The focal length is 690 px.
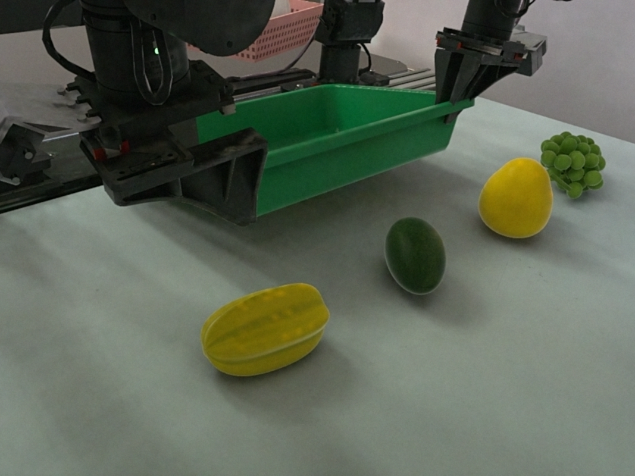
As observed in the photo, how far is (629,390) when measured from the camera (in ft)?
1.813

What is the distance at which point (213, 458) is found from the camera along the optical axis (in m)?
0.449

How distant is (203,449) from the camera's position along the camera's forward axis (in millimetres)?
455

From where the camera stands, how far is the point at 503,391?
53.6cm

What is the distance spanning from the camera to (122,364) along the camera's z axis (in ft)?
1.706

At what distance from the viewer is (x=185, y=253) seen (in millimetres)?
670

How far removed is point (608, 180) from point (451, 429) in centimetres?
56.8

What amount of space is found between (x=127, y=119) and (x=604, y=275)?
0.515 meters

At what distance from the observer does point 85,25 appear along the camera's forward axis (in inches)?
15.51

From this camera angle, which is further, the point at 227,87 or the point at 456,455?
the point at 456,455

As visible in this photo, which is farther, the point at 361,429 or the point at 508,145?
the point at 508,145

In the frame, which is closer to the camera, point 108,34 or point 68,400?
point 108,34

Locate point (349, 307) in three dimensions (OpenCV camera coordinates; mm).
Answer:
(28, 62, 615)

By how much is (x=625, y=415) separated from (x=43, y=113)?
1.498ft

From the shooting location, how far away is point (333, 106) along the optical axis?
0.985 metres

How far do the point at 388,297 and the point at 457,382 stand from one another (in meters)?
0.119

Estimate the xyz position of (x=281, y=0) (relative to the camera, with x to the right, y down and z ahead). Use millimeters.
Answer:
(-70, -458, 1340)
